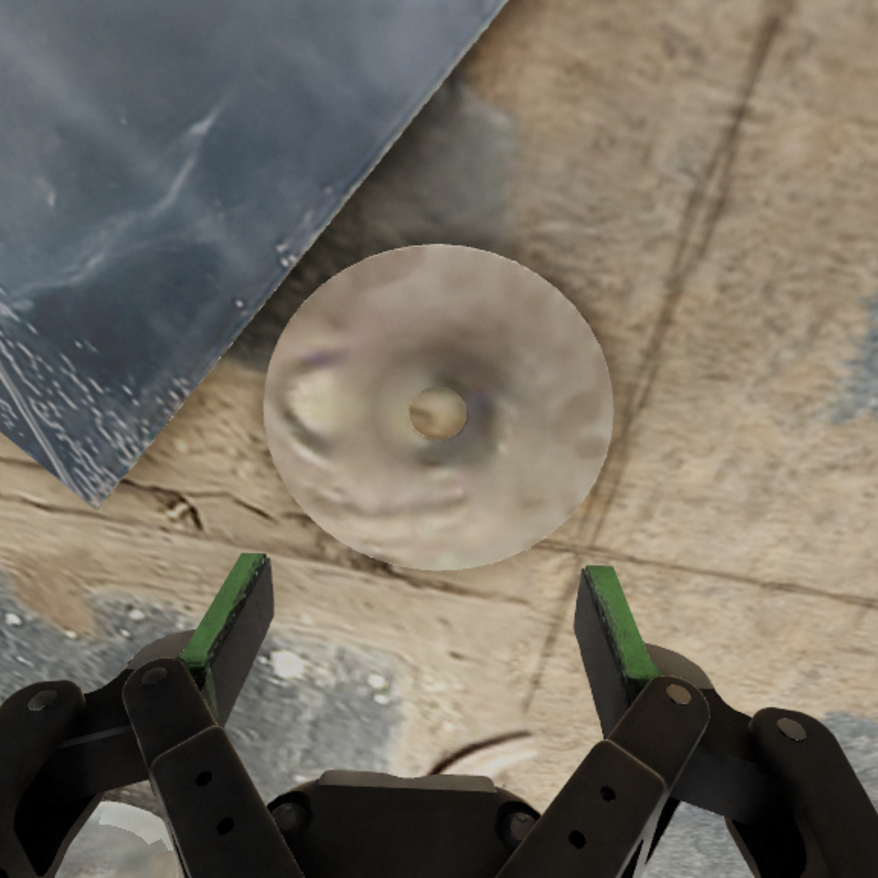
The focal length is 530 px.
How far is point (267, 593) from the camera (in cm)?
14.6
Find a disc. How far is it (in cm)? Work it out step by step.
Location: (558, 377)
Opposite edges: (263, 406), (612, 406)
Size in the image = 612 - 263 = 349 px
Real size: about 9.8 cm
Depth = focal length * real size / size in the image = 530 * 9.8 / 349 = 14.9 cm
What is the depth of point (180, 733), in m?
0.094
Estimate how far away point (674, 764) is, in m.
0.090
